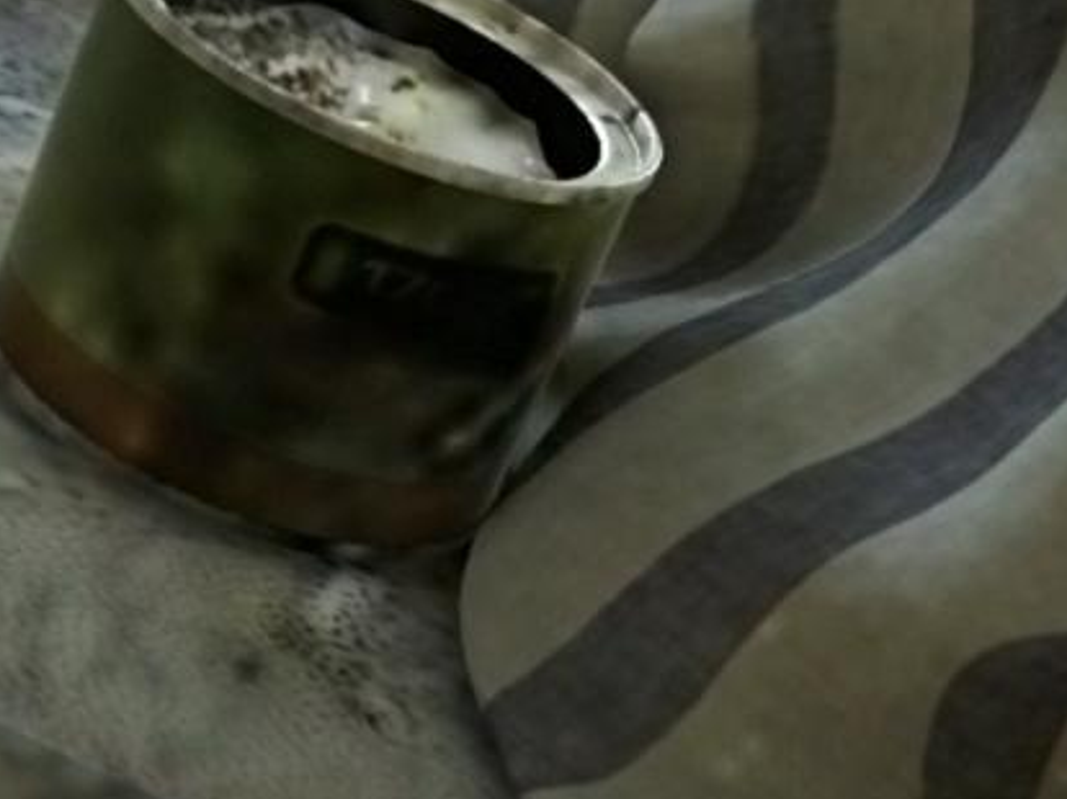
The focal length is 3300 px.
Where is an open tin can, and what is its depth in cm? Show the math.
Position in the image: (256, 96)
Endpoints: (54, 114), (556, 361)
Apparent size = sqrt((556 - 54)^2 + (361 - 114)^2) = 559 px
Actual size: about 8.0 cm
Distance = focal length * actual size / apparent size = 3300 * 8.0 / 559 = 47.2 cm
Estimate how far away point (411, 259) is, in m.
0.445
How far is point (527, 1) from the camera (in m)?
0.556
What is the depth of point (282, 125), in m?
0.440
